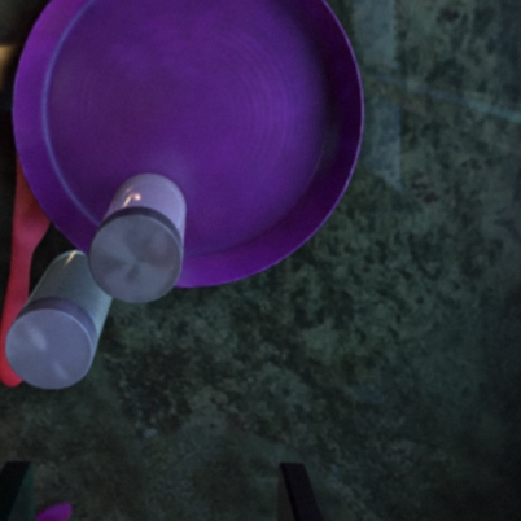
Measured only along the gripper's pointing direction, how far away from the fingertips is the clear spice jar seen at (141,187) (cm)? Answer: 17.8 centimeters
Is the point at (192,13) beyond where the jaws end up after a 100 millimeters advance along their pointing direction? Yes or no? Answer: Yes
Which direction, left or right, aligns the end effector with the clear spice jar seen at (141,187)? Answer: Left
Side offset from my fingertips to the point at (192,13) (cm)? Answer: Right by 1.4 centimeters
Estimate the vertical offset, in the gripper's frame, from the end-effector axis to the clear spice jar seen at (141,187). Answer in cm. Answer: Up by 5.8 centimeters
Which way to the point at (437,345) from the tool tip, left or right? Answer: Right
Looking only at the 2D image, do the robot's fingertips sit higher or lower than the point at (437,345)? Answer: Lower
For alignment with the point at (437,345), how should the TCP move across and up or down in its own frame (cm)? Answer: Right by 16.5 centimeters, down by 4.5 centimeters
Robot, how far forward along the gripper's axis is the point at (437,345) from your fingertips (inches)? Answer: 8.7 inches
